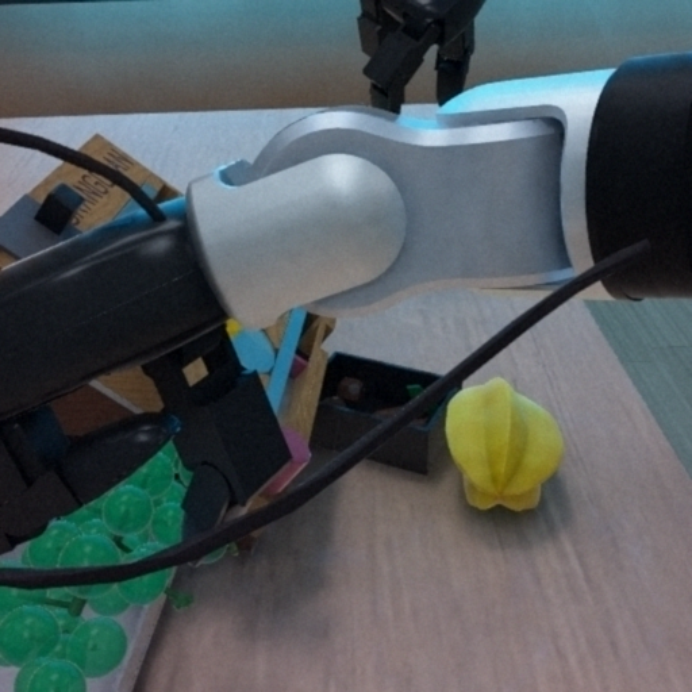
Distance from the yellow starfruit seen at <479, 433> to the point at <687, 552>? In millimeters, please. About 122 mm apart.
Distance from the point at <466, 97> to the point at <662, 81>? In millimeters, please. About 54 mm apart.
Distance from the point at <371, 134> to the point at <541, 648>? In millimeters, please. About 275 mm apart.
Distance from the point at <483, 418> to the point at <596, 433>? In millimeters, please. About 103 mm apart.
The yellow starfruit seen at <479, 433> or the point at <371, 134>: which one is farther away from the camera? The yellow starfruit seen at <479, 433> is further away.
Is distance camera to the point at <662, 81> smaller than 400 mm? (Y/N) Y.
What's the camera's distance to the point at <596, 433>? In millimeters, please. About 550 mm from the camera.
Determine whether the point at <483, 418> or the point at <541, 648> is closer to the camera. The point at <541, 648> is closer to the camera.
